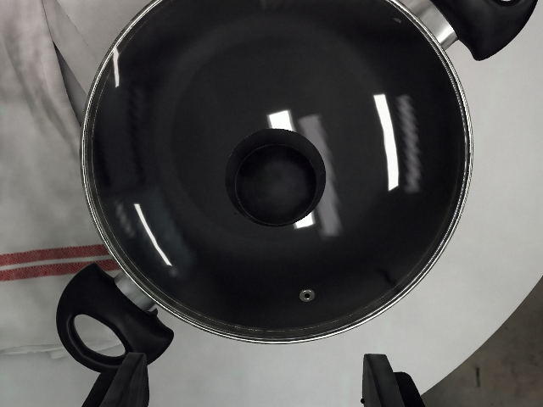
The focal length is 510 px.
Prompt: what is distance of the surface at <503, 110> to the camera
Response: 42.0 cm

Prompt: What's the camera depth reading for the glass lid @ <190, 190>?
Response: 30.4 cm

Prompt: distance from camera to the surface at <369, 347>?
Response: 47.8 cm

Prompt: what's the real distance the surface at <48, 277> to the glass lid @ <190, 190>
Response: 22.3 cm

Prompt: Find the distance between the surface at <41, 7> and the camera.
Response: 39.4 cm

